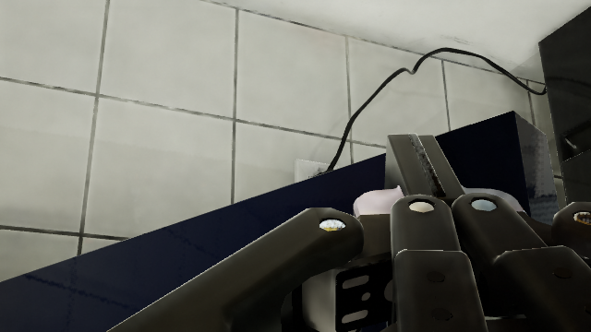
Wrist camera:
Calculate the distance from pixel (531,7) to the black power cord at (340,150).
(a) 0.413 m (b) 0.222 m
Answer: a
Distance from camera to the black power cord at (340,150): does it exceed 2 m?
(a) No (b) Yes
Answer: a
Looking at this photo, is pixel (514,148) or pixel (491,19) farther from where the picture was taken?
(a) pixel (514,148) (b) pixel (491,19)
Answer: b
